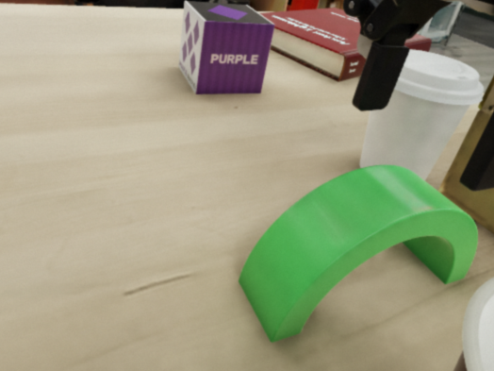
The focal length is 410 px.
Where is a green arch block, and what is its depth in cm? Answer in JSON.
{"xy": [382, 220], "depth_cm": 19.7}
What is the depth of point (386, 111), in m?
0.319
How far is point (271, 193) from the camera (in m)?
0.314
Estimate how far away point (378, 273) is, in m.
0.259
